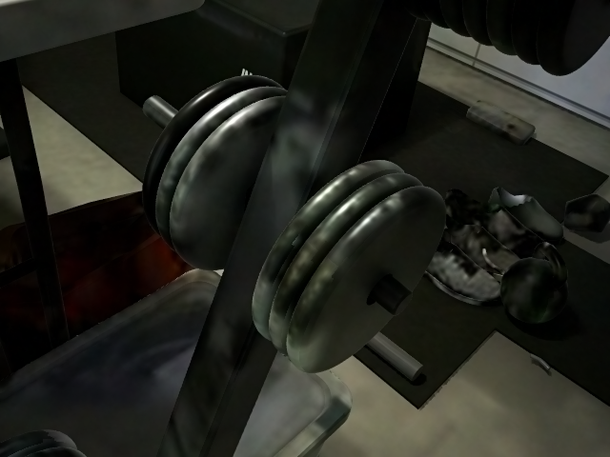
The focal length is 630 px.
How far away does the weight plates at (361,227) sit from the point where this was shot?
~39.1 cm
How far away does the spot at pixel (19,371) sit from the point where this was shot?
~98.3 cm
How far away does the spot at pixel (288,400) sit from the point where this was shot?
~101.4 cm
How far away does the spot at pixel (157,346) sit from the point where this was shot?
~106.3 cm
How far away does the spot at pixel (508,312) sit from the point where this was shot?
~157.6 cm
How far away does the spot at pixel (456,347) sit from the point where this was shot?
~147.1 cm
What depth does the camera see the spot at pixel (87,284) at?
~108.9 cm
